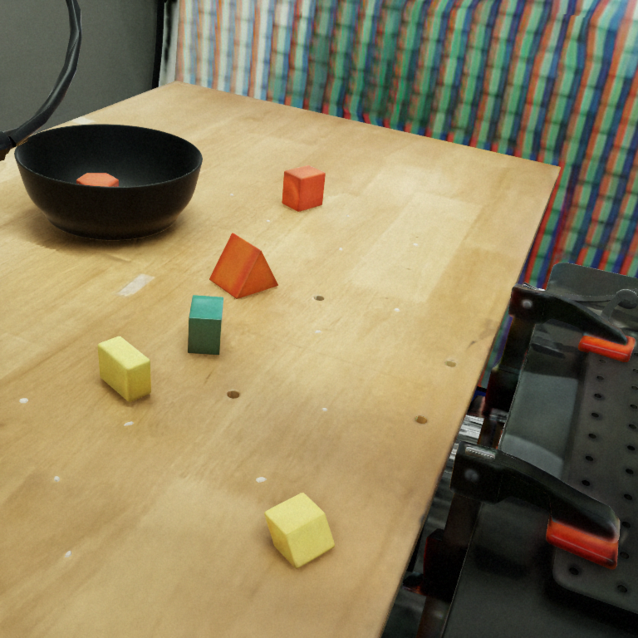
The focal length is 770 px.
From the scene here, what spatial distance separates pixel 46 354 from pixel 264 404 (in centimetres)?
16.4

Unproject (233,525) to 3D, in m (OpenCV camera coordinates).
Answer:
(-0.049, 0.117, 0.434)

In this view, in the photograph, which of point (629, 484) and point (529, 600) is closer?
point (529, 600)

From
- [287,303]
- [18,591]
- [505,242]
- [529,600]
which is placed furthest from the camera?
[505,242]

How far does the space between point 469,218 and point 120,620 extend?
2.003 feet

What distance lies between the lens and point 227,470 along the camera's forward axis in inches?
18.55

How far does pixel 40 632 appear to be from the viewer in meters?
0.363

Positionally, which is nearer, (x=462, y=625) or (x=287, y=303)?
(x=462, y=625)

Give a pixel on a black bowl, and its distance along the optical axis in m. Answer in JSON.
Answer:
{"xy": [167, 184], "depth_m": 0.680}

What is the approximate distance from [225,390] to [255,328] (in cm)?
8.7

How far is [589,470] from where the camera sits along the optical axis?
491mm

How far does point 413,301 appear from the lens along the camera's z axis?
26.78 inches

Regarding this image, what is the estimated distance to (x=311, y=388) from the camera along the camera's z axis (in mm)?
553

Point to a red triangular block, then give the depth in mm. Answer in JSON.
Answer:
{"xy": [243, 257], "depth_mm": 652}

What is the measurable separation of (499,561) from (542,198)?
0.606 m

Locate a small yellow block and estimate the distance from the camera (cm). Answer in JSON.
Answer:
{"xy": [306, 542], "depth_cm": 41.5}

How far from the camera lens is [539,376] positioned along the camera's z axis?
0.600m

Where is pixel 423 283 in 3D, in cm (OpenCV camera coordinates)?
(9.7, -3.3, 71.2)

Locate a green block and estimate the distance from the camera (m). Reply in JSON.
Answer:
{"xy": [209, 331], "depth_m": 0.563}

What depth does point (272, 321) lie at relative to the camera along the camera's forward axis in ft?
2.056

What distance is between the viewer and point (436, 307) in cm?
67.6
